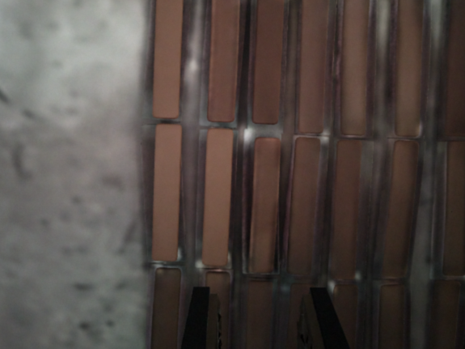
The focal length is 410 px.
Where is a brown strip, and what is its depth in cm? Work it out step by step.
Position in the image: (228, 75)
Edges: (210, 49), (238, 51)
Size in the image = sqrt((238 - 210)^2 + (51 - 49)^2) = 28 px
Physical size: about 1.3 cm
Distance from the camera = focal length * physical size / size in the image = 410 * 1.3 / 28 = 19.0 cm
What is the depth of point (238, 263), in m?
0.198
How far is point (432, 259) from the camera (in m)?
0.197
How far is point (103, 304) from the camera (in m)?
0.199
